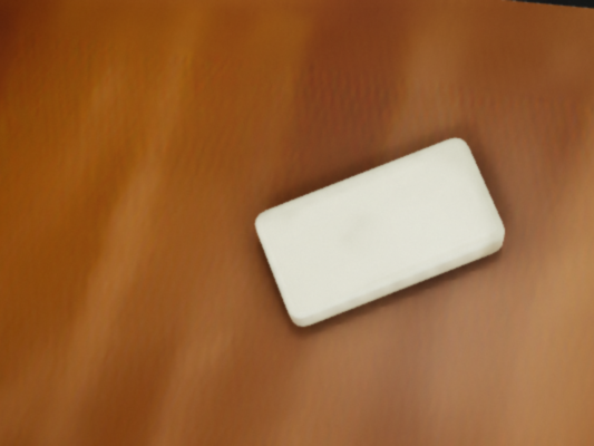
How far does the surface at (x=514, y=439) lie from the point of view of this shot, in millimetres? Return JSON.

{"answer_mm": 294}

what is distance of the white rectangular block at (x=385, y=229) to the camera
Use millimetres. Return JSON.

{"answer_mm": 298}

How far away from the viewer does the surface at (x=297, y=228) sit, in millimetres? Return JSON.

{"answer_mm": 300}

